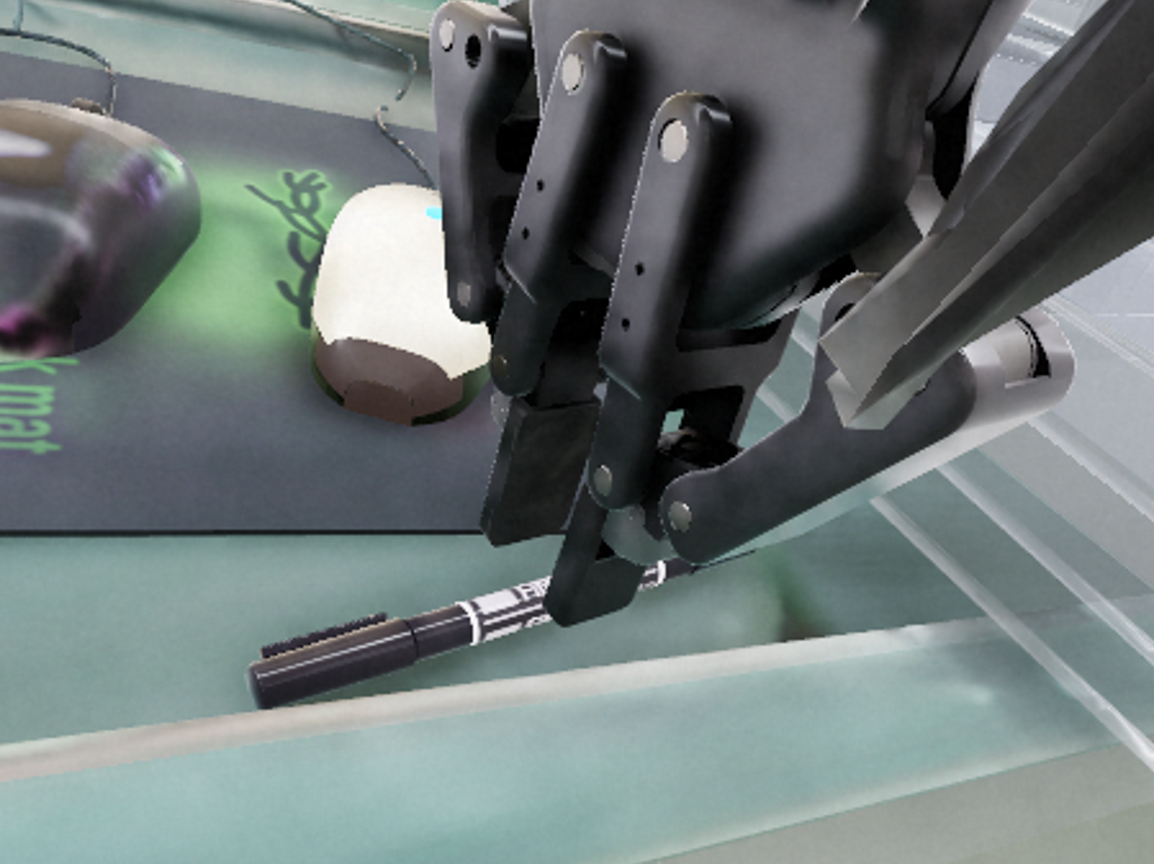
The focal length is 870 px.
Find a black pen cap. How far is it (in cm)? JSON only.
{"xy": [307, 680], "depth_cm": 16.9}
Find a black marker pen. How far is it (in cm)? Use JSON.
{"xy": [520, 615], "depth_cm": 19.8}
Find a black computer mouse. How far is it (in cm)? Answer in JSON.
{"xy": [29, 276], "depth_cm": 21.1}
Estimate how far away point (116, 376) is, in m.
0.224
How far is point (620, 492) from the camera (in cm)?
15.4
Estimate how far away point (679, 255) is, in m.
0.127
